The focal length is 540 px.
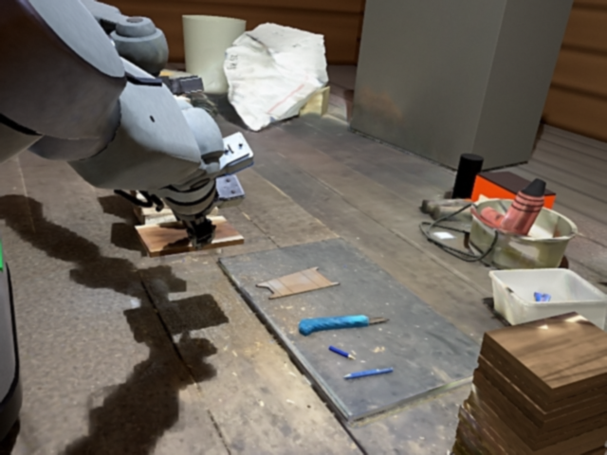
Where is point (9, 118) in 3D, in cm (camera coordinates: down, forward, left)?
(-5.2, 25.8, 14.1)

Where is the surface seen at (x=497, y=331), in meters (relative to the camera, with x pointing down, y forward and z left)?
(0.135, 0.700, -0.252)

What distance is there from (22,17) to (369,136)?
2.258 m

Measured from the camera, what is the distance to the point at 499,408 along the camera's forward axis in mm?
686

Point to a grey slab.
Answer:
(413,340)

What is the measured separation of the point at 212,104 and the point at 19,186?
1153 millimetres

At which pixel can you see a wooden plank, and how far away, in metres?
[583,352], 0.675 metres

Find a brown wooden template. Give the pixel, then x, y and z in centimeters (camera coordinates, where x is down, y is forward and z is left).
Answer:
(307, 277), at (11.0, 119.6, -0.9)

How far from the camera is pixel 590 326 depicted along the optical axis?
0.731m

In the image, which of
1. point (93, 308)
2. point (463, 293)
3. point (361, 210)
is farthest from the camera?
point (361, 210)

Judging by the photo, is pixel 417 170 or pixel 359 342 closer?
pixel 359 342

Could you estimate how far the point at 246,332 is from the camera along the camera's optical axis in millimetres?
1019

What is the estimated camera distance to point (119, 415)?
0.804 metres

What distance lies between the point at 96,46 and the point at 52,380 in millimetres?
724

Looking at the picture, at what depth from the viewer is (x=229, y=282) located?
1.176 meters

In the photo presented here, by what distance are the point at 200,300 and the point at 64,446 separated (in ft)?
1.348

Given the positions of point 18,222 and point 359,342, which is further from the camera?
point 18,222

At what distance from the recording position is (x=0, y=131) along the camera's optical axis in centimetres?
26.0

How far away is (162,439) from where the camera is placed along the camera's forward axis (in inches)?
30.34

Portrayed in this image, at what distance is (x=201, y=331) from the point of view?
1010 millimetres
